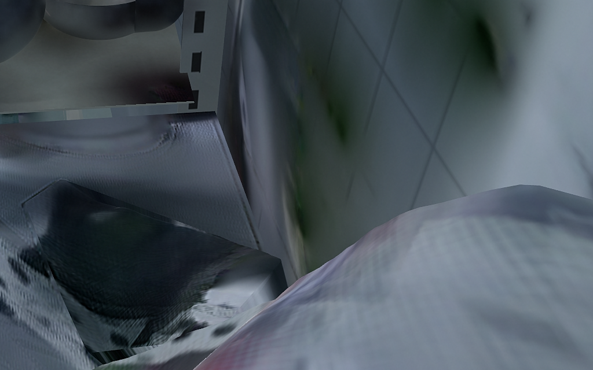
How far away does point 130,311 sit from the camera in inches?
17.63

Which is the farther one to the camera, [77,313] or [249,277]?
[77,313]

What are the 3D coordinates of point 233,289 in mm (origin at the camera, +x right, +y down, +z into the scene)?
(-33, 55, 412)

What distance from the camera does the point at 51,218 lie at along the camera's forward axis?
1.699 feet

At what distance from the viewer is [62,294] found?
0.473 meters

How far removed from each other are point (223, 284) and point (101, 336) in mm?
89

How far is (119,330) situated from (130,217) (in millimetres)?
88

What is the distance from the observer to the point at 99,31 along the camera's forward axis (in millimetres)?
650

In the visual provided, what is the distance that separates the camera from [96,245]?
19.43 inches

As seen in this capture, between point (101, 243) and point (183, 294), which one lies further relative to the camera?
point (101, 243)

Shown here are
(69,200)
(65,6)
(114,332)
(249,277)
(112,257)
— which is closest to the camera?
(249,277)

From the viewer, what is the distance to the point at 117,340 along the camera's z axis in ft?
1.459

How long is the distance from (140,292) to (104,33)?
286 mm

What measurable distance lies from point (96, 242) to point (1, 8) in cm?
20.1

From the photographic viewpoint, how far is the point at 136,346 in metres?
0.429

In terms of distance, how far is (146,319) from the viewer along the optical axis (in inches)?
17.03

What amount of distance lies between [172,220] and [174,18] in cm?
23.9

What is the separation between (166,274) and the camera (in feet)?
1.487

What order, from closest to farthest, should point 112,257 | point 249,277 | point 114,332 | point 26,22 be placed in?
point 249,277 → point 114,332 → point 112,257 → point 26,22

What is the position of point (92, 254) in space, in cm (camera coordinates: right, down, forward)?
(-12.8, 4.4, 49.0)

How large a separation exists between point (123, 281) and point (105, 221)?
59 mm

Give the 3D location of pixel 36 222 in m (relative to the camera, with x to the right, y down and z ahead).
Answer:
(-0.171, 0.025, 0.513)

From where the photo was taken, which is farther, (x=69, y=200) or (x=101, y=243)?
(x=69, y=200)
